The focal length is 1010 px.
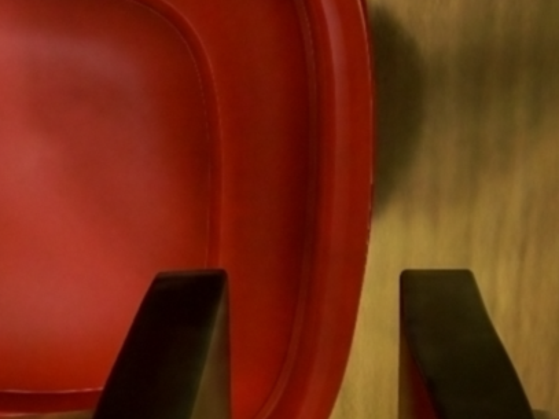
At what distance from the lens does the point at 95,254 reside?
0.155m

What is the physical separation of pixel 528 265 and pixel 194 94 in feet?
0.389

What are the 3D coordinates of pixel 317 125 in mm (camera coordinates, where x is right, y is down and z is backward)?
(6, -12, -149)

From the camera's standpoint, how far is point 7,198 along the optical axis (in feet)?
0.500

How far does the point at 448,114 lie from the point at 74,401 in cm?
11.0

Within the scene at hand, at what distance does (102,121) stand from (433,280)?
6.9 centimetres

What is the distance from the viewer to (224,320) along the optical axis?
0.097 meters

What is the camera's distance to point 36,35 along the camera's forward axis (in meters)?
0.144

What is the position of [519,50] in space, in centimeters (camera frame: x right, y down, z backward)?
(5.3, -3.5, -22.2)

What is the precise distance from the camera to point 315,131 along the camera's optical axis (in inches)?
5.88

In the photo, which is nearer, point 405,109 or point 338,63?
point 338,63

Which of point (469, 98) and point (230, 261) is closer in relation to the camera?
point (230, 261)

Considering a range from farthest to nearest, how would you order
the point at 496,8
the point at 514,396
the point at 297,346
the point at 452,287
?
the point at 496,8 → the point at 297,346 → the point at 452,287 → the point at 514,396

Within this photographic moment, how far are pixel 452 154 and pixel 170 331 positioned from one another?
154 millimetres

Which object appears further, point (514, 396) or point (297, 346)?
point (297, 346)

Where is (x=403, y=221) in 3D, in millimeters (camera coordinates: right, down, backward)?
(29, 3, -235)

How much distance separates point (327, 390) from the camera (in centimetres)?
15.3

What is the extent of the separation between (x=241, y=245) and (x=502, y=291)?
0.107 meters

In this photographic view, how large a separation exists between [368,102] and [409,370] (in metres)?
0.064

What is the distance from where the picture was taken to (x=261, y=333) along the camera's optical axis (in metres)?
0.157

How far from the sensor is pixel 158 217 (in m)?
0.152

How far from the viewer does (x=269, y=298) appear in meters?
0.155

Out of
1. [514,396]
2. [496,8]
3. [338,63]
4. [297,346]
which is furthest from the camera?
[496,8]
